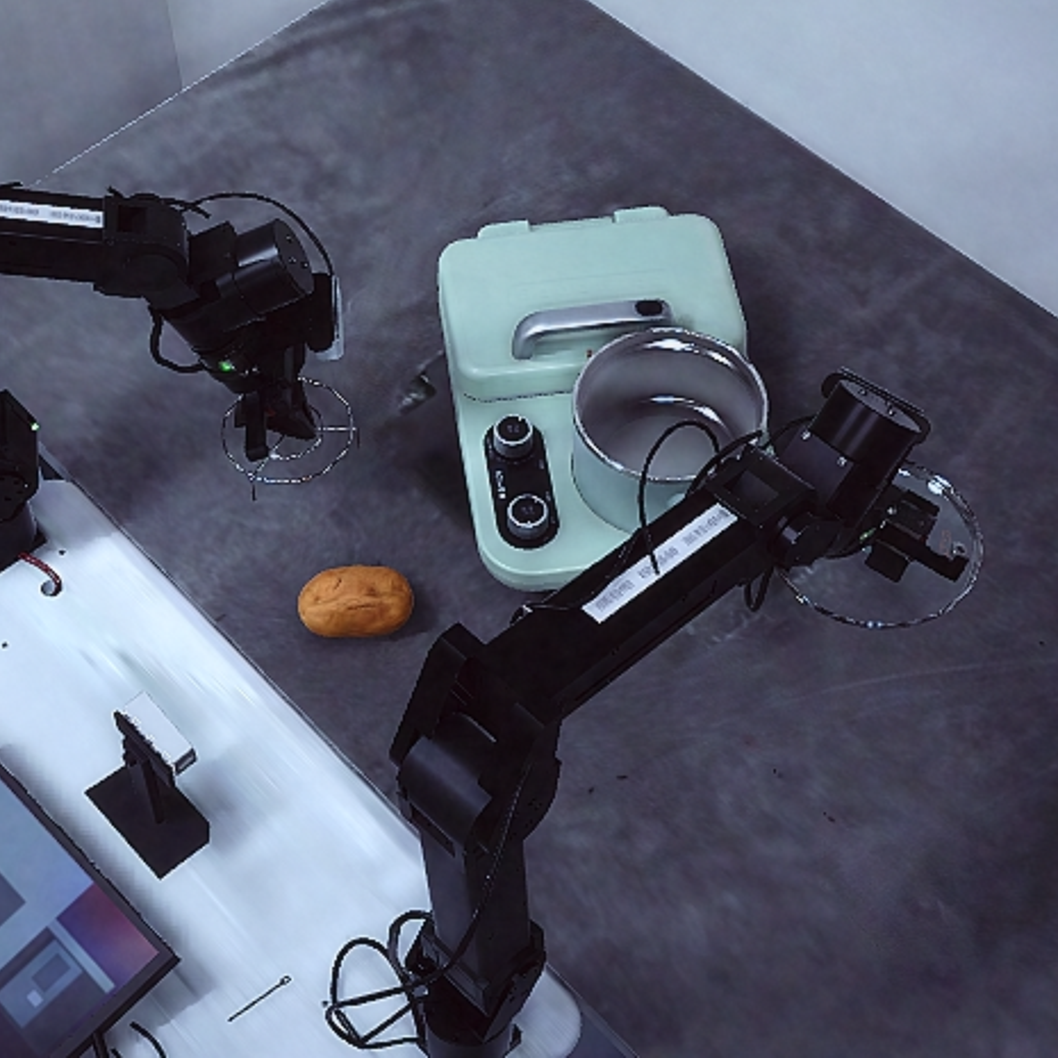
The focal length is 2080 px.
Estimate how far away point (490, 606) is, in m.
1.760
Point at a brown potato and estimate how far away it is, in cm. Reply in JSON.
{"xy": [344, 594], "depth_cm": 171.5}
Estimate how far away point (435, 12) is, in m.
2.191
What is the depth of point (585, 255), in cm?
186.1
